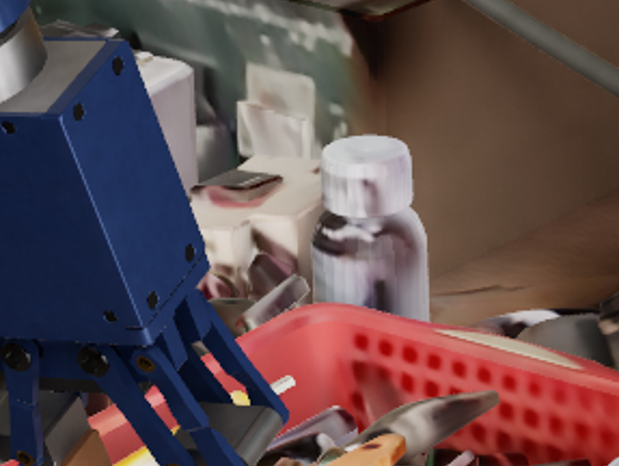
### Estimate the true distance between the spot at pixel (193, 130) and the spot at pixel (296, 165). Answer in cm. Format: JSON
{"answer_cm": 7}

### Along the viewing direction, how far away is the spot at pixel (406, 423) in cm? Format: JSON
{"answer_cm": 146}

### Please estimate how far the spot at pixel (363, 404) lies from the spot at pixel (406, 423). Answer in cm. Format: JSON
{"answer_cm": 10}

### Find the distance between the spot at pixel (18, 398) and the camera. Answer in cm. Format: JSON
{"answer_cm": 112}

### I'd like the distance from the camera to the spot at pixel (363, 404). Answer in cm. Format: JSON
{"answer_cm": 156}

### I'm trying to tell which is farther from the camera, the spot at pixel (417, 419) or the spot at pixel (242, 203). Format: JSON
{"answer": "spot at pixel (242, 203)"}

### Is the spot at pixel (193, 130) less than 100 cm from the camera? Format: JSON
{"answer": false}

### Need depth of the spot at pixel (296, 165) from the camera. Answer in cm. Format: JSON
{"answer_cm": 172}

